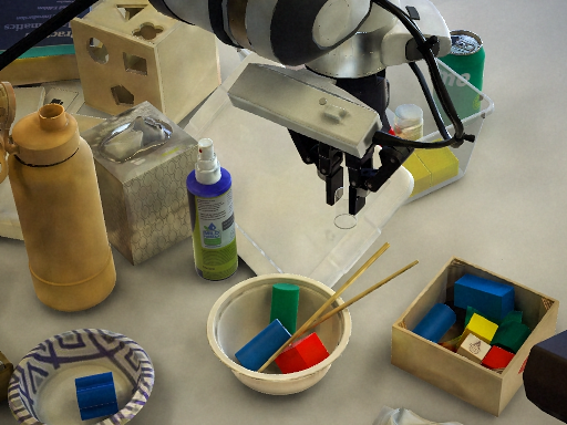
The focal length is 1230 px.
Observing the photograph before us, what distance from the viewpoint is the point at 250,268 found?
144.6cm

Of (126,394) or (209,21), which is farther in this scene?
(126,394)

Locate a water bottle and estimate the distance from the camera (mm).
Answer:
(55, 239), 1325 mm

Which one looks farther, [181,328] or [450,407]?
[181,328]

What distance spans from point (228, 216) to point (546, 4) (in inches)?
28.64

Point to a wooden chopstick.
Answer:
[402, 270]

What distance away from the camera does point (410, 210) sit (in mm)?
1512

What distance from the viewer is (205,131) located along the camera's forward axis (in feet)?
5.132

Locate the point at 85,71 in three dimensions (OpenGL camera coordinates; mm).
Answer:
(-265, 190, -1649)

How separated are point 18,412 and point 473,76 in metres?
0.711

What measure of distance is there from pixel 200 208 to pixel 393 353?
0.264 m

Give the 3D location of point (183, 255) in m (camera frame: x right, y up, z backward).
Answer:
(-0.120, -0.051, -1.467)

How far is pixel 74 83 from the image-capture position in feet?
5.686

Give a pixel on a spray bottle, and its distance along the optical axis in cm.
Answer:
[213, 231], 137.6 cm

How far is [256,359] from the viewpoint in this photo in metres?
1.300

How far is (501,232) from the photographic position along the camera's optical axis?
1477mm

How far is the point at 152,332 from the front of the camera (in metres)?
1.375

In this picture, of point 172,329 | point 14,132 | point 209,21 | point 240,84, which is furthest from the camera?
point 172,329

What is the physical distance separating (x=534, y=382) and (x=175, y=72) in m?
1.187

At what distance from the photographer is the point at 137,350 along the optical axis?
4.281 ft
